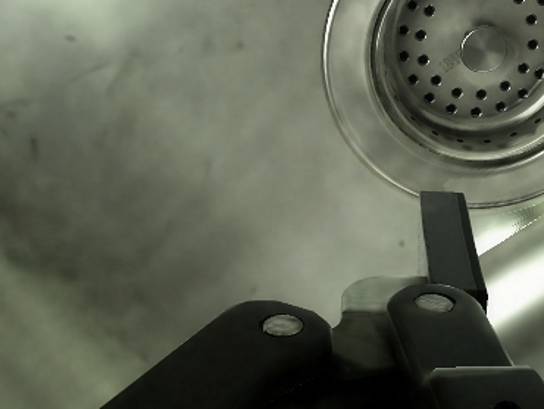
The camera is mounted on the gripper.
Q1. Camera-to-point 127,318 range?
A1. about 40.5 cm

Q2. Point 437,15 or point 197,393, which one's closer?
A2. point 197,393

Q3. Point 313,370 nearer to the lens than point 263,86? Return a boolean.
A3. true

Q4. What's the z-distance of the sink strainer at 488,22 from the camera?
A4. about 39.3 cm

